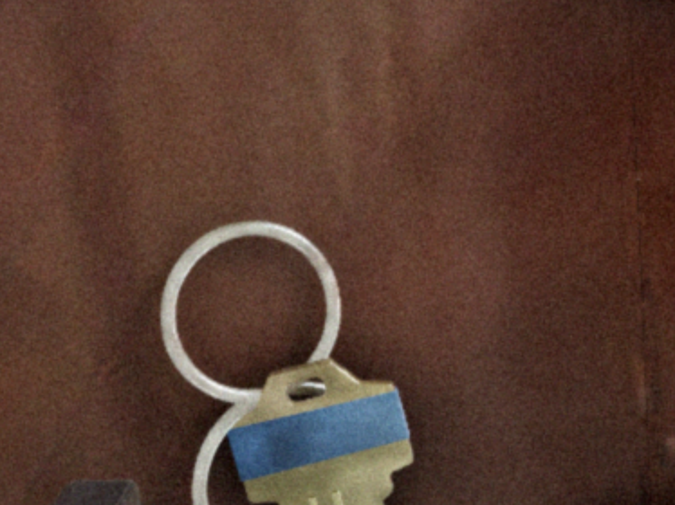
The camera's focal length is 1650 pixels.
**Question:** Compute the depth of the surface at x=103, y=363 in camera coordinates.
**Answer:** 211mm

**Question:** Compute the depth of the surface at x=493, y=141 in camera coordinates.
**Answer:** 221mm

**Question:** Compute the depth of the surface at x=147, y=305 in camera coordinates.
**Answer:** 212mm

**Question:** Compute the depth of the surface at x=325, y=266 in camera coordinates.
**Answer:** 214mm

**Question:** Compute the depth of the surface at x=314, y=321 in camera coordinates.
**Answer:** 218mm

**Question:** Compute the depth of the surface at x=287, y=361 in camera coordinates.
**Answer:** 218mm

